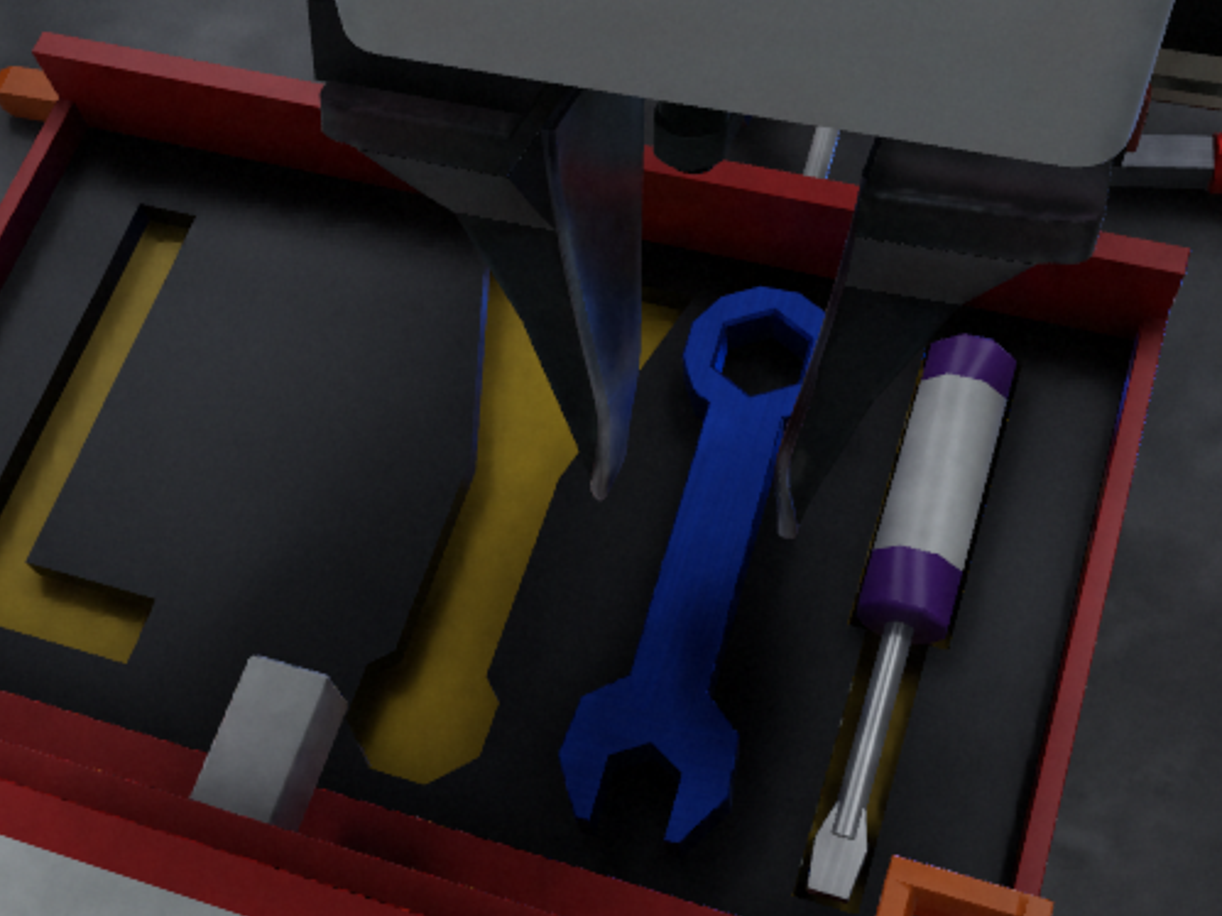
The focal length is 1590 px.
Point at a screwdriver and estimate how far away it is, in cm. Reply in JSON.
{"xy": [961, 459], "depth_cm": 28.4}
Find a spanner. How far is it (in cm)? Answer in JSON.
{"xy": [630, 716], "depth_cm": 27.2}
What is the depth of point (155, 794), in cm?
22.8
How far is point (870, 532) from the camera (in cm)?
29.1
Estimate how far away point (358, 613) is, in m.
0.298
